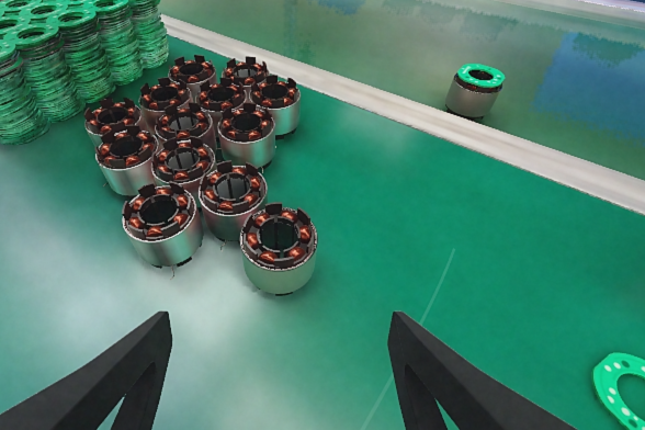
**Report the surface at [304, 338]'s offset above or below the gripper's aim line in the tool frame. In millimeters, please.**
70 mm down

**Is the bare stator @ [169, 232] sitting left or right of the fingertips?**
Left

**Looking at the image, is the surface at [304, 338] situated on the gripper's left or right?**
Right

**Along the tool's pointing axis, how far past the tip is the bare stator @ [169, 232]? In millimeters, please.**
About 88 mm

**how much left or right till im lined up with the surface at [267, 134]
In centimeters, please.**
1.2 cm left

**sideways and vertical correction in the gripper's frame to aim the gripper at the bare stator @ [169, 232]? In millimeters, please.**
65 mm left, then 17 mm down

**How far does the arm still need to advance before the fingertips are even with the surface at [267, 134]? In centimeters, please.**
About 17.5 cm

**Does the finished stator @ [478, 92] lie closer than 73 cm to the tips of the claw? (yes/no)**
Yes

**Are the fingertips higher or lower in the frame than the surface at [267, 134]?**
Lower

